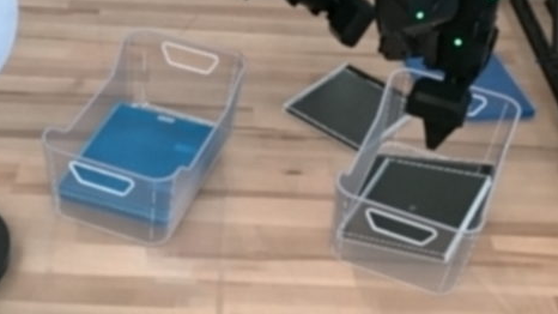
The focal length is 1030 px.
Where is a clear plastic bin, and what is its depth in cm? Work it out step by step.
Location: (165, 82)
Endpoints: (91, 100), (209, 171)
Apparent span = sqrt((209 - 91)**2 + (171 - 100)**2) = 138 px
True span ~ 16.4 cm
Depth = focal length * true span / apparent span = 1030 * 16.4 / 138 = 122.4 cm
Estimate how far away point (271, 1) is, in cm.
155.8
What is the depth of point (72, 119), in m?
1.302
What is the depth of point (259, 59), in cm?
143.4
